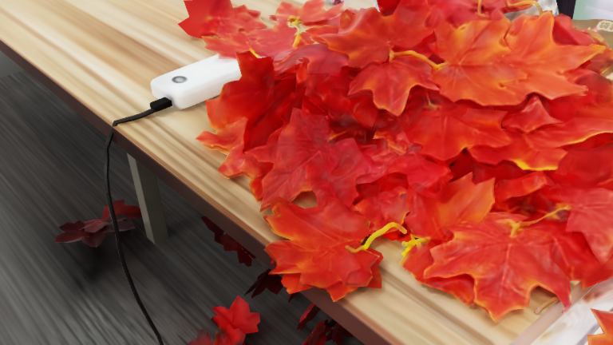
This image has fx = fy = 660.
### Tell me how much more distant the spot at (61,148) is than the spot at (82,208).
0.29 metres

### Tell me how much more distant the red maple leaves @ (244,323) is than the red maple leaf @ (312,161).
0.83 metres

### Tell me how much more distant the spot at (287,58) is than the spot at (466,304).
0.20 metres

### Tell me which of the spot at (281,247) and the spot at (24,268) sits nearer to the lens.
The spot at (281,247)

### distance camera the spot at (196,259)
1.73 metres

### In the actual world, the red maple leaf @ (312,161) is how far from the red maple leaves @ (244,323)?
0.91 metres

